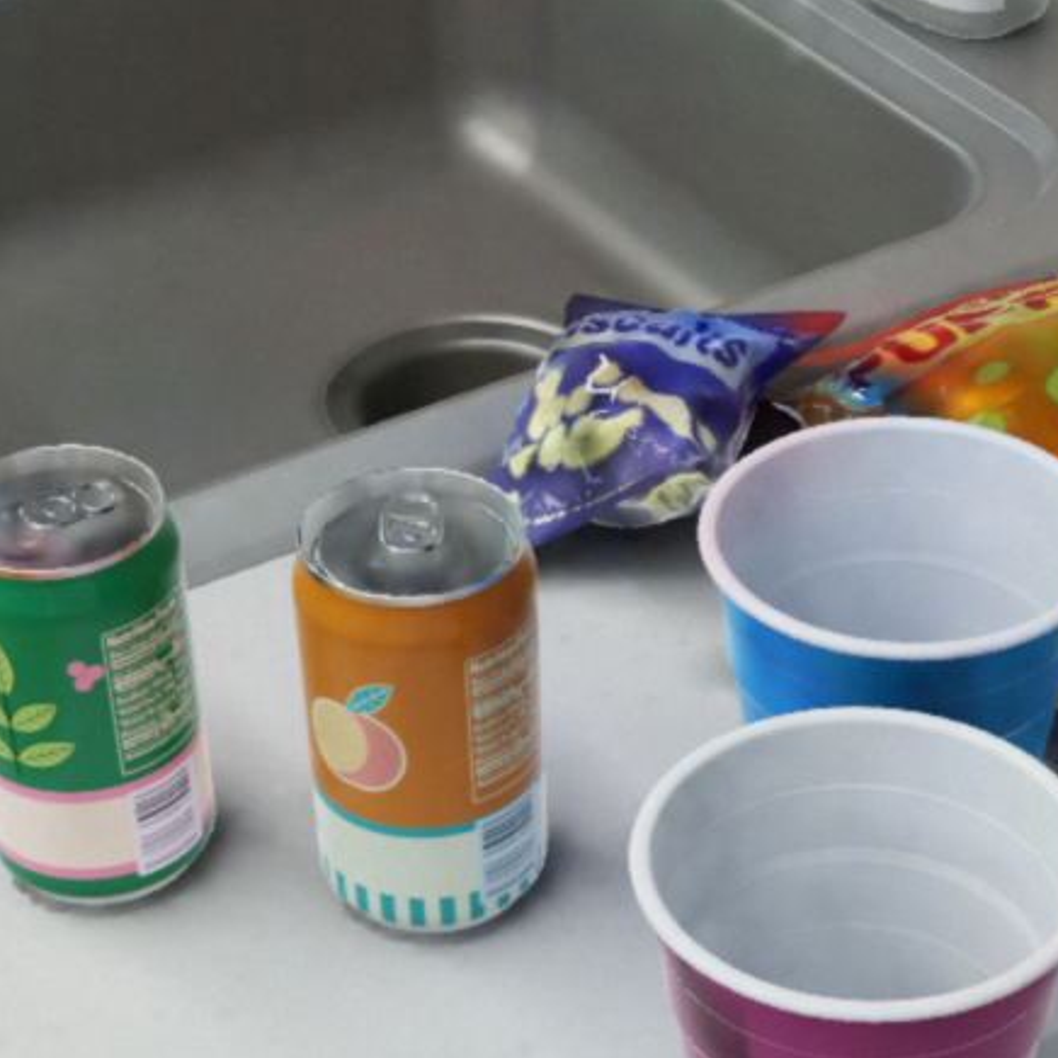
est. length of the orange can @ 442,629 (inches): 4.4
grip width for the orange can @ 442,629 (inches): 2.2
